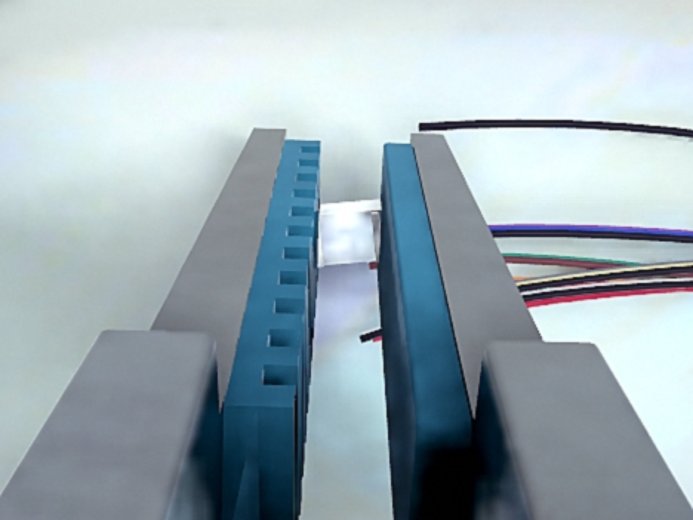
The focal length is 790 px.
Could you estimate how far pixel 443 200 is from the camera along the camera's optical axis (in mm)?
70

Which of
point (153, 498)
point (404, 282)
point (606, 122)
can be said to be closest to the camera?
point (153, 498)

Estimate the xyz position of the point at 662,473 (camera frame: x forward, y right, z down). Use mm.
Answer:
(31, 13, 9)

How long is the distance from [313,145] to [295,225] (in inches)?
0.80

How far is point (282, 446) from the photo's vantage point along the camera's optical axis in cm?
4.5

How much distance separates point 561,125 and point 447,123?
0.015 metres

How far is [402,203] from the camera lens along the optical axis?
70 mm

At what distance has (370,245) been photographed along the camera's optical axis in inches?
3.46

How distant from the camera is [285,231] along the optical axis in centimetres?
6.4

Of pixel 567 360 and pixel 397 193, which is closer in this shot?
pixel 567 360

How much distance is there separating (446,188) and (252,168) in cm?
1.9

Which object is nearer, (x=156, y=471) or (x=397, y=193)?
(x=156, y=471)

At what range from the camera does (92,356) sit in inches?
1.48

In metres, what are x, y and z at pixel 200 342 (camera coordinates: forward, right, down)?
(0.039, -0.007, 0.004)

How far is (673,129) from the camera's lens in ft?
0.339

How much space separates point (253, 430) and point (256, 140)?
45 millimetres

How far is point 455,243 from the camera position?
6.2 cm

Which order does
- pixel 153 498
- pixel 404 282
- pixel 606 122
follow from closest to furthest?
pixel 153 498
pixel 404 282
pixel 606 122

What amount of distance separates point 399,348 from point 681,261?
70mm

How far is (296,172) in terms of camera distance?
0.076 meters

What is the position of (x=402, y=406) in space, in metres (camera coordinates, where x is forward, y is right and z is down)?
(0.052, 0.004, 0.010)

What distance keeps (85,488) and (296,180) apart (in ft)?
0.161

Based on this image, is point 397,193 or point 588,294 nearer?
point 397,193
